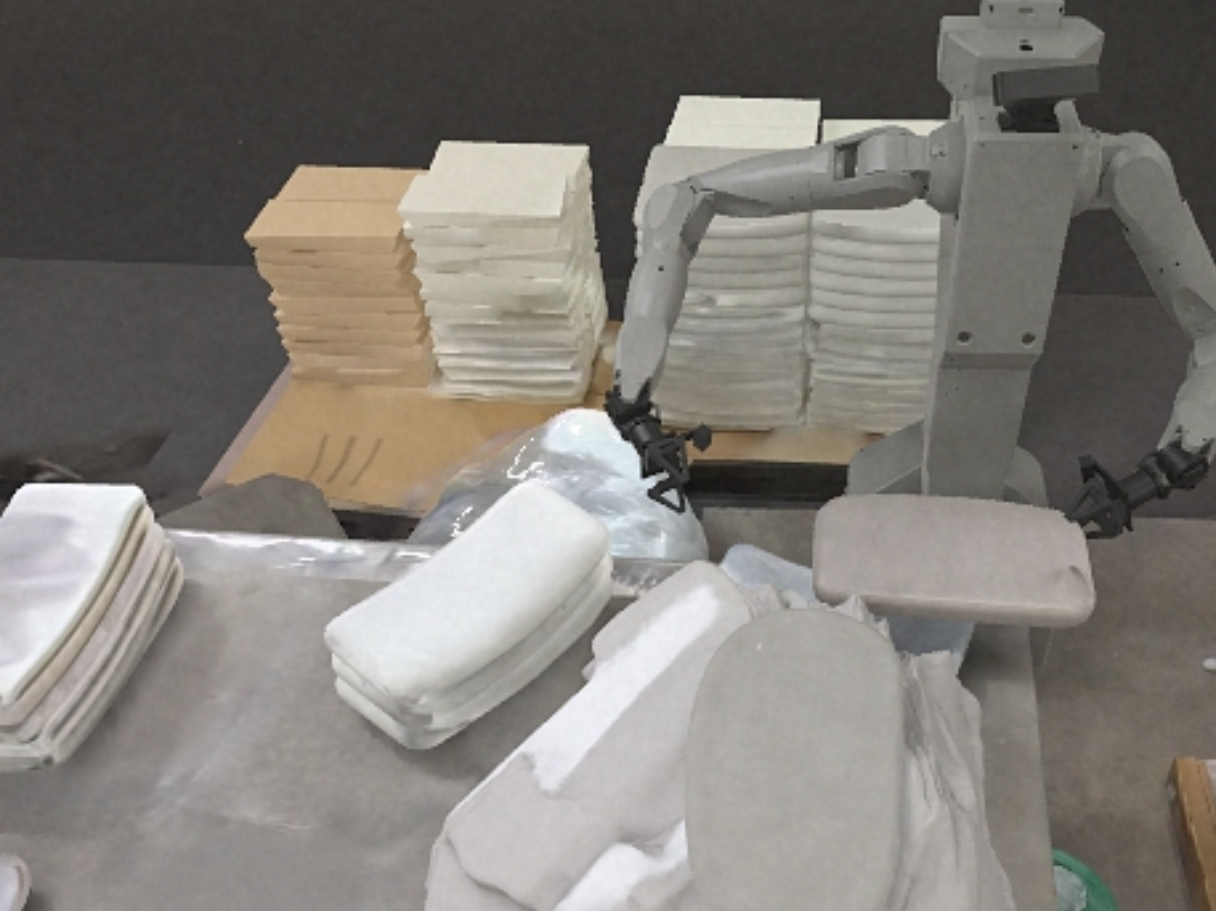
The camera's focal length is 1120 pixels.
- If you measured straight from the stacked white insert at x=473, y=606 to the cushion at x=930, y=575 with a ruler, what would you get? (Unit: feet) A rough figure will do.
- 2 ft
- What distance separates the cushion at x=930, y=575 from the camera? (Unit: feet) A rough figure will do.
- 6 ft
